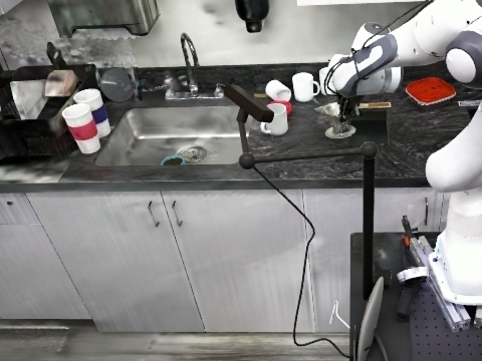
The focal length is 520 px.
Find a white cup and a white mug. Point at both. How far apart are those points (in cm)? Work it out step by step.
White cup: pixel (82, 127), depth ≈ 176.6 cm
White mug: pixel (273, 87), depth ≈ 201.6 cm
Offset across the image ≈ 65.2 cm
Depth offset = 201.6 - 176.6 = 25.0 cm
Total distance = sqrt(offset across the image^2 + depth offset^2) = sqrt(65.2^2 + 25.0^2) = 69.8 cm
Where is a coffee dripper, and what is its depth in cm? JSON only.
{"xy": [339, 126], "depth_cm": 163.3}
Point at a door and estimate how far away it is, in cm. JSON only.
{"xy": [142, 287], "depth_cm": 206.5}
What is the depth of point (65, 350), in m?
2.220
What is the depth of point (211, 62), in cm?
210.8
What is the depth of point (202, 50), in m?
2.077
